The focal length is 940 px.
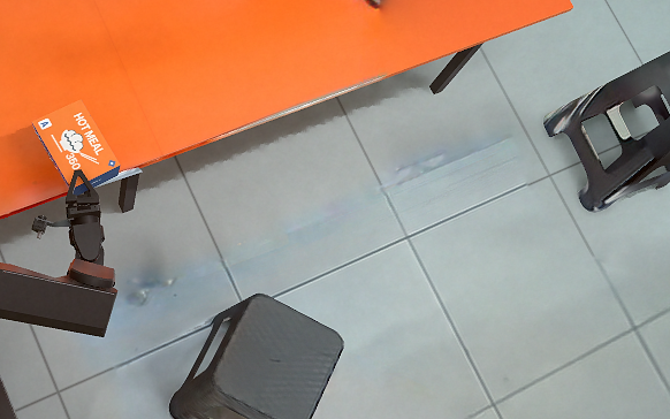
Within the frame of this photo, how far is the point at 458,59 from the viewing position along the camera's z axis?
307.3 cm

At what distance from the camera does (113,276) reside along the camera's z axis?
167.8 cm

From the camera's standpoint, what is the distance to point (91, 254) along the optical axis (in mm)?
1889

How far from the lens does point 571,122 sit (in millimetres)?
3255

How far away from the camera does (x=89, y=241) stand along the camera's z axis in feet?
6.22

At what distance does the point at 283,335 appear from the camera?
2.37 m

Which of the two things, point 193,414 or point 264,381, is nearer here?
point 264,381

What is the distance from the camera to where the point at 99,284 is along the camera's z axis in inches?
63.94

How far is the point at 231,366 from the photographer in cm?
231.7

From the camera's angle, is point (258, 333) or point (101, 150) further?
point (258, 333)

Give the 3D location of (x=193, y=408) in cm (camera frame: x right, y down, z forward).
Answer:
(-38.2, 53.8, 253.7)

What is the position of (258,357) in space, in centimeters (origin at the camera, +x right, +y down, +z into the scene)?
(-19.1, 37.0, 234.0)

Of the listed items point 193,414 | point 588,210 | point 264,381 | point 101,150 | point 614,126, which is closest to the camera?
point 101,150

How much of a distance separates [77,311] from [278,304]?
0.84m

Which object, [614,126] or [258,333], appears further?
[614,126]

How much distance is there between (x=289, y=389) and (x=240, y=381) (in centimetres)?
12.6

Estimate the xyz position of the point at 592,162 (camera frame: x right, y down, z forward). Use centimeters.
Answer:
(88.3, -16.0, 322.1)

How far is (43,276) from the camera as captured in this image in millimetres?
1583

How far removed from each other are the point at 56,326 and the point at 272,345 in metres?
0.83

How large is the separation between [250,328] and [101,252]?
56.4 centimetres

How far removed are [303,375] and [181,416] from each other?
1.696ft

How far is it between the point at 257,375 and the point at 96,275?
787 mm

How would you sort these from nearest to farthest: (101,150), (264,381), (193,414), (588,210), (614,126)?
(101,150) < (264,381) < (193,414) < (614,126) < (588,210)
